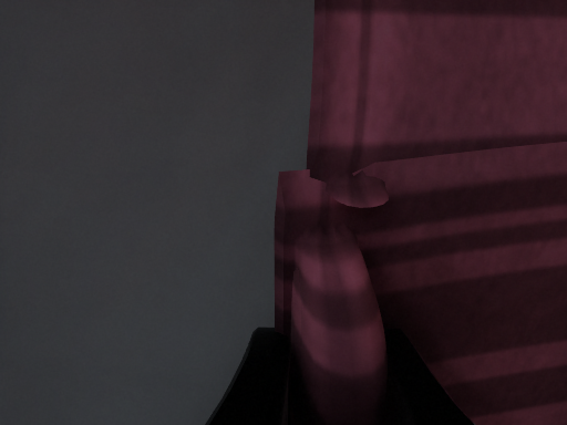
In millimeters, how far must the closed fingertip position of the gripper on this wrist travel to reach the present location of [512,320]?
39

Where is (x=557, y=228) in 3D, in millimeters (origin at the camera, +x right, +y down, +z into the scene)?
(51, 3, 112)

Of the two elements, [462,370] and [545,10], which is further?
[462,370]

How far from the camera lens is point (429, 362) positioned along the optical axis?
0.121 m

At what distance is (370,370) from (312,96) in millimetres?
44

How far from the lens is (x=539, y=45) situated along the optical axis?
4.06 inches

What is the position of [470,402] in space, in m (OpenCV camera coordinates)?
(0.040, 0.041, 0.130)

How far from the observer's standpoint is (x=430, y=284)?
0.366ft

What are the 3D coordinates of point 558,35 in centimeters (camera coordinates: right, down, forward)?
(4.8, -3.1, 10.4)

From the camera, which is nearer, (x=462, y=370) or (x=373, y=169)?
(x=373, y=169)

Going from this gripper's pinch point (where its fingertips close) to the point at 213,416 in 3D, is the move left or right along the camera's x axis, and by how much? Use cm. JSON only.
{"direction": "left", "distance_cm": 1.8}

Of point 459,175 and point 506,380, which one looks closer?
point 459,175

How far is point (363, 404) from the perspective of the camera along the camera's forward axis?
0.308 feet

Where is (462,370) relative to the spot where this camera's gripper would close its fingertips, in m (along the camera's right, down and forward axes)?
(0.029, 0.003, 0.006)

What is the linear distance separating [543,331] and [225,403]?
7.2 cm

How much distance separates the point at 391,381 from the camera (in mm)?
102

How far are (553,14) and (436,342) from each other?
0.064 metres

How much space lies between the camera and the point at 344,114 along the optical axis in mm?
96

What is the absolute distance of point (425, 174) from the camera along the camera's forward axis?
0.331 ft

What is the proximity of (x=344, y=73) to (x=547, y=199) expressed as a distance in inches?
1.74

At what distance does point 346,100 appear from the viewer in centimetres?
9.6

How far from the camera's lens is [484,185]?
0.103 m

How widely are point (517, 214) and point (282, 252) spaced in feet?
0.142

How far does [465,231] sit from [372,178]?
2.2cm
